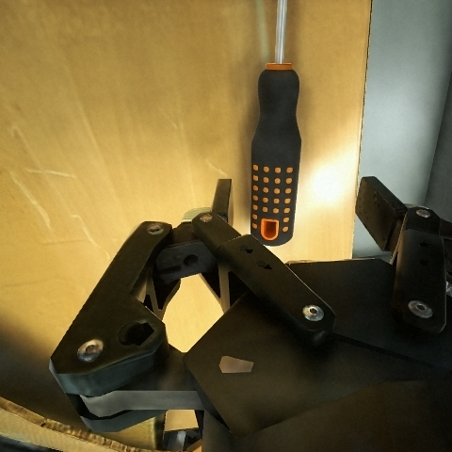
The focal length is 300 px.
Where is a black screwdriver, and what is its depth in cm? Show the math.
Position in the image: (278, 149)
Edge pixels: (258, 123), (297, 123)
Size in pixels = 297 - 258 = 39 px
Physical size ~ 2.1 cm
Depth = focal length * physical size / size in pixels = 300 * 2.1 / 39 = 16.2 cm
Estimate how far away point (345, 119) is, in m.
0.18
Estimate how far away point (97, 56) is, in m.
0.15
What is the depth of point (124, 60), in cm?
15.6
